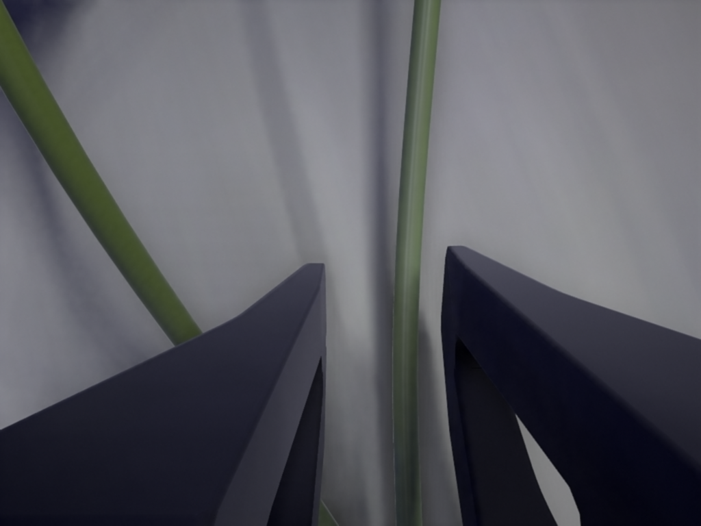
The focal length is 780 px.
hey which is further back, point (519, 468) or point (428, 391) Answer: Point (428, 391)
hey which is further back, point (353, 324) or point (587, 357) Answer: Point (353, 324)
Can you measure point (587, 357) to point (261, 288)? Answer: 0.085 m
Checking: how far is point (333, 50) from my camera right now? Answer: 0.144 m
